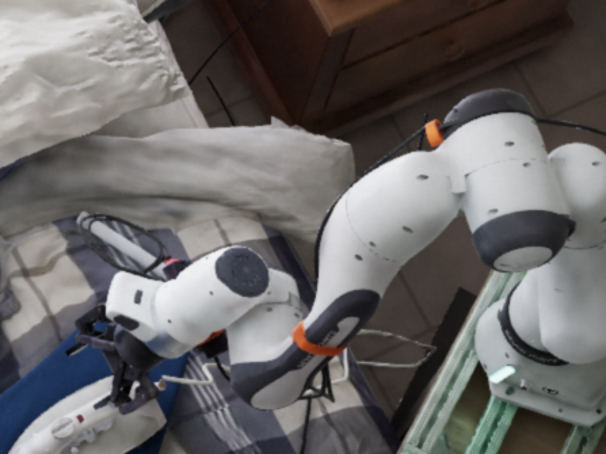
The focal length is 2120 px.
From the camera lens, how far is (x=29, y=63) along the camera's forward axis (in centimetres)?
284.1

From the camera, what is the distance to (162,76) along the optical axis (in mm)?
2987

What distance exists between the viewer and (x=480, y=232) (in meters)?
2.407

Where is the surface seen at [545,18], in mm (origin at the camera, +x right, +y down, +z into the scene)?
(457, -393, 4007)

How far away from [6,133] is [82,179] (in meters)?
0.338

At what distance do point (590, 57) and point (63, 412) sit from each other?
5.242 feet

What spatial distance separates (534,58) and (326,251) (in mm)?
1708

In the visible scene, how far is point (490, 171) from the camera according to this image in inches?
94.90

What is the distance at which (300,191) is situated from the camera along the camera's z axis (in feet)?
10.630

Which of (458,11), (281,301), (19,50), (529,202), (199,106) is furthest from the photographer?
(199,106)

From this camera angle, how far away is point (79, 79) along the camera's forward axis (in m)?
2.898

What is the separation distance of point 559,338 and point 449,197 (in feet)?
1.125

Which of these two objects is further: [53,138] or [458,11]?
[458,11]

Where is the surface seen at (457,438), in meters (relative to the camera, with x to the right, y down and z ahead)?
(0.220, 0.302, 3.030)

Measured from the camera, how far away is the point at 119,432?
2958 millimetres

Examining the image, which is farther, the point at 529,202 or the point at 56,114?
the point at 56,114

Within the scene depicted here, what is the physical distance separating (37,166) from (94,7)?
283 millimetres

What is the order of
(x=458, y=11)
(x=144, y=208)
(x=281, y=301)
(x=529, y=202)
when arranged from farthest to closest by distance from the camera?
(x=458, y=11) → (x=144, y=208) → (x=281, y=301) → (x=529, y=202)

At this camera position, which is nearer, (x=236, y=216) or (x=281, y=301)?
(x=281, y=301)

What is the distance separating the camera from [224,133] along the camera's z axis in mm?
3225

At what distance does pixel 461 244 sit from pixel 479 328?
930mm

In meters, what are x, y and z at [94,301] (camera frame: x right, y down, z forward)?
(-0.305, 0.109, 3.098)

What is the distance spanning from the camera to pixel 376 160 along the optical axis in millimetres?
3995
